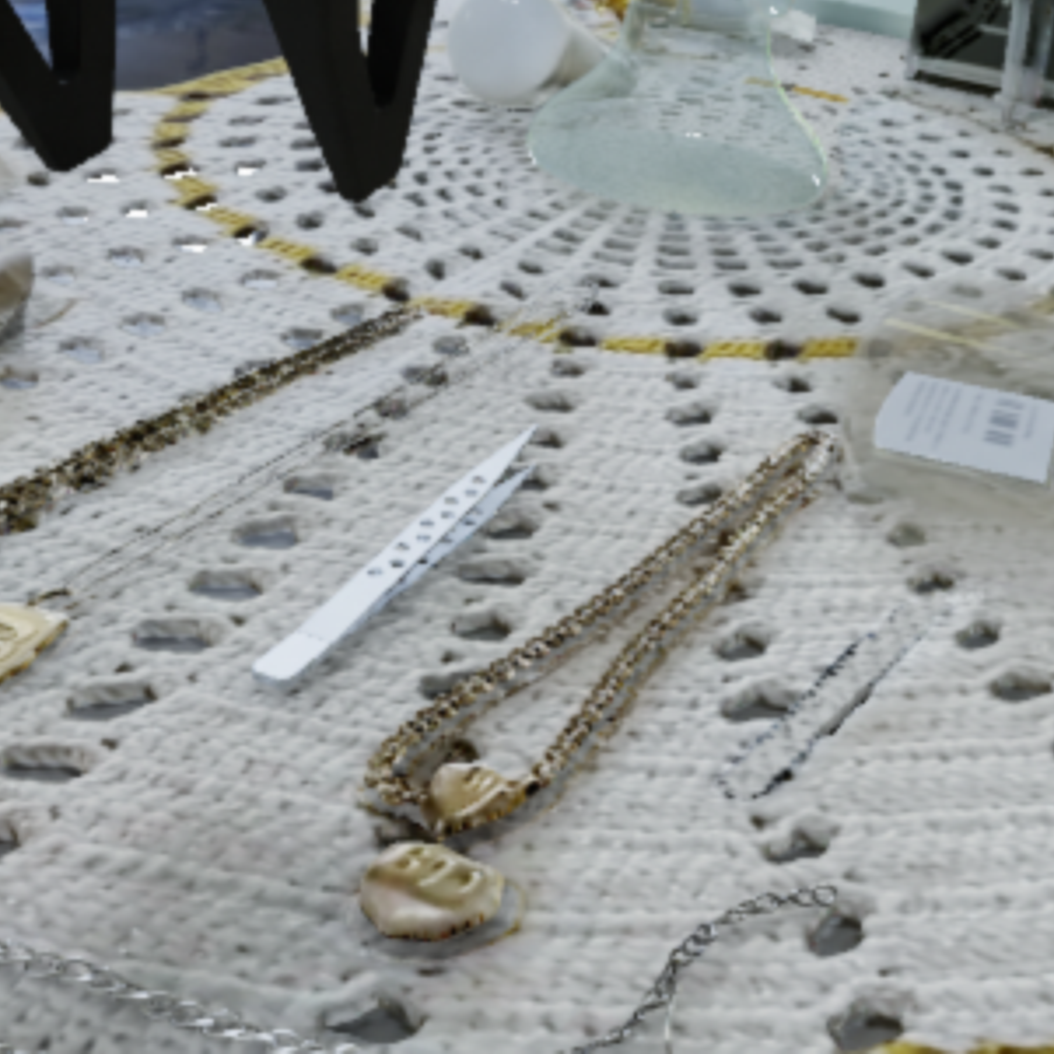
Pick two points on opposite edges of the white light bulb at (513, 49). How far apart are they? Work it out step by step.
True span: about 6.3 cm
Opposite edges: (469, 94), (560, 3)
Span in pixels = sqrt((560 - 469)^2 + (94 - 3)^2) = 129 px
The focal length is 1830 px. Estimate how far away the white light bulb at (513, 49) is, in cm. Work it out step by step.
Distance from the camera = focal length * true span / span in pixels = 1830 * 6.3 / 129 = 89.4 cm
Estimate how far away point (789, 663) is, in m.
0.455
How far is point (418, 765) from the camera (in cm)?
39.4
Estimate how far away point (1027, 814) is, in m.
0.409
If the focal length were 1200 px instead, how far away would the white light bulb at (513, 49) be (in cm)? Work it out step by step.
Distance from the camera = focal length * true span / span in pixels = 1200 * 6.3 / 129 = 58.6 cm
